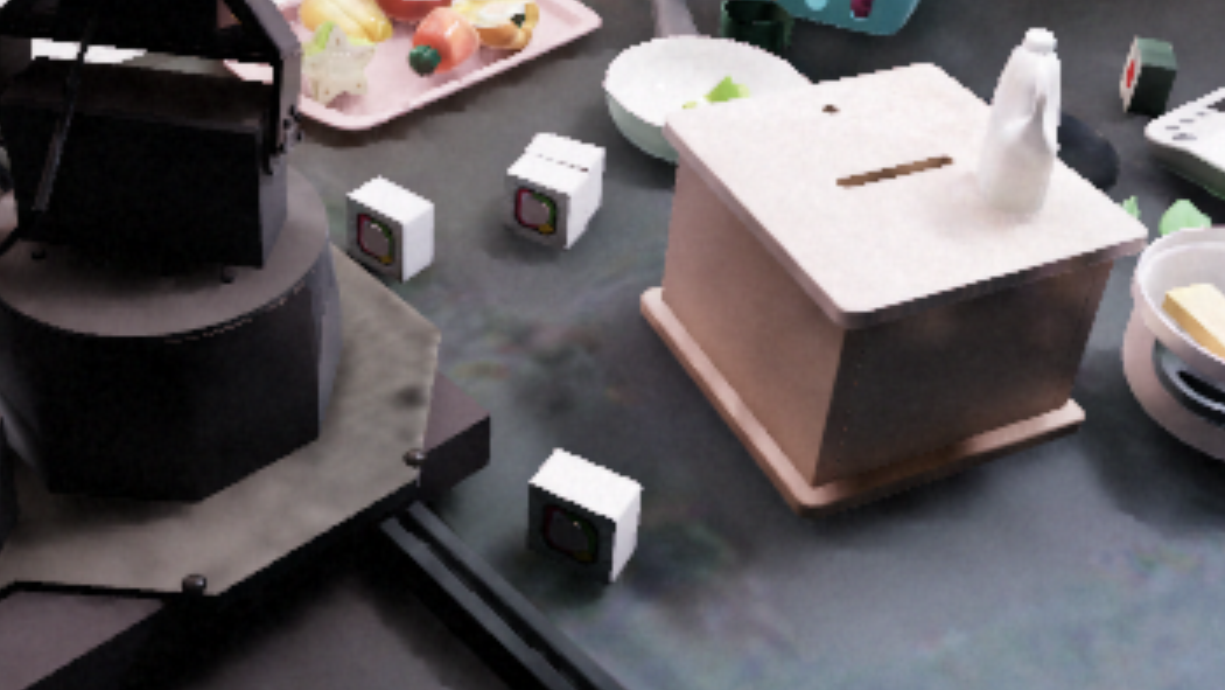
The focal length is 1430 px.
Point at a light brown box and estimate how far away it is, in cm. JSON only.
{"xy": [873, 355], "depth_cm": 55.4}
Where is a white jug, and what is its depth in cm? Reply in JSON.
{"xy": [1020, 127], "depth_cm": 56.4}
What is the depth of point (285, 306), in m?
0.50
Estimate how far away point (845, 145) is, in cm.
62.1
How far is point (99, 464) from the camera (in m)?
0.50
